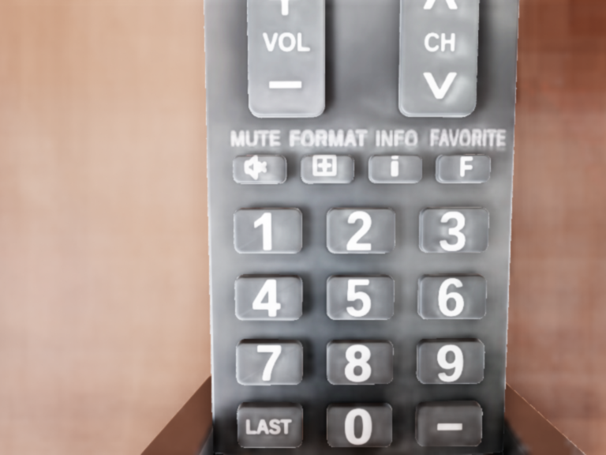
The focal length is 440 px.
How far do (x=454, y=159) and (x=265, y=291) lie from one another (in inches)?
1.40

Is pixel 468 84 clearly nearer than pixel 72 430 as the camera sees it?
Yes

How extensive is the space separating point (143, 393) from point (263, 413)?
54 mm

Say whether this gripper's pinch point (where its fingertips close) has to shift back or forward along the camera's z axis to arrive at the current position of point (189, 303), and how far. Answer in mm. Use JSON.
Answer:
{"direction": "forward", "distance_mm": 18}

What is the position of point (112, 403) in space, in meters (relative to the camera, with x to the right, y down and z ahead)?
(-0.047, 0.044, 0.112)

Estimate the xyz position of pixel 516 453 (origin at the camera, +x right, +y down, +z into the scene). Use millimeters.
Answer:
(34, 36, 69)

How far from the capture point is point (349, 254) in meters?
0.07

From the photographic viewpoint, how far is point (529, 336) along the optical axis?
106 mm

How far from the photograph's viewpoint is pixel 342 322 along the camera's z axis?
7.0 cm

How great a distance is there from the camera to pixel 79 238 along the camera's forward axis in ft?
0.35

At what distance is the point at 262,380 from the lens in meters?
0.07

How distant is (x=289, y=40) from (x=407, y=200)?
0.098ft

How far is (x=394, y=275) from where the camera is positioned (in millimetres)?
69

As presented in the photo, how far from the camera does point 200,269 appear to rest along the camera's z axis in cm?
10.8

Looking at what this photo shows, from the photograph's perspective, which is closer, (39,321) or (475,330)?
(475,330)

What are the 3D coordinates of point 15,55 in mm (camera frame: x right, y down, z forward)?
(-66, -40, 104)

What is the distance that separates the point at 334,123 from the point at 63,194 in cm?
7.4

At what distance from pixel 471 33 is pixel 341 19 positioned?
20 millimetres

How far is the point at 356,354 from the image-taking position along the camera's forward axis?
0.07 meters

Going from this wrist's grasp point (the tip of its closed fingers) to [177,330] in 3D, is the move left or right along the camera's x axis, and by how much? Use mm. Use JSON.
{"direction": "left", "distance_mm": 39}

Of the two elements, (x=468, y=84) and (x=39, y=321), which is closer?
(x=468, y=84)

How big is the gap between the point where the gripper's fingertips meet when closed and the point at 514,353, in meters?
0.05

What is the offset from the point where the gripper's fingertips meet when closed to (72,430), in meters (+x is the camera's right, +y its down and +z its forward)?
(-0.066, 0.017, 0.022)

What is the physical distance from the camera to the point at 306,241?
69 mm

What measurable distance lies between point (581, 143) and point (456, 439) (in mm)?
75
